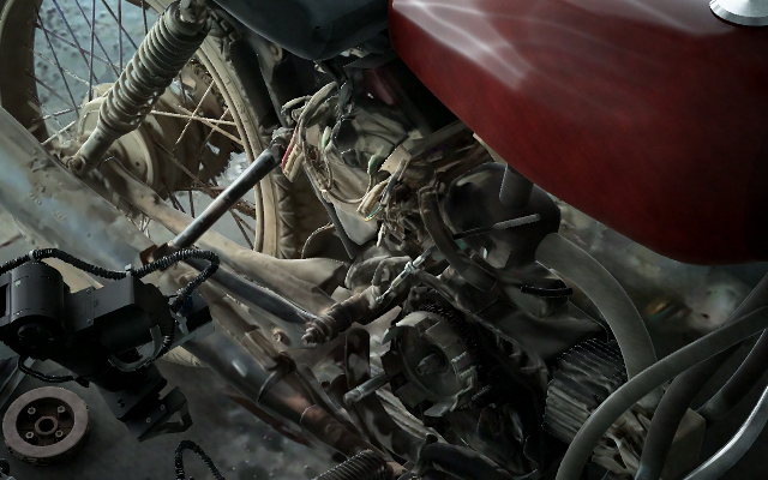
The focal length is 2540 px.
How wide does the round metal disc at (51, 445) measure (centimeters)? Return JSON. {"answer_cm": 10}
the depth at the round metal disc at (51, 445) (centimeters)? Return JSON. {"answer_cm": 306}
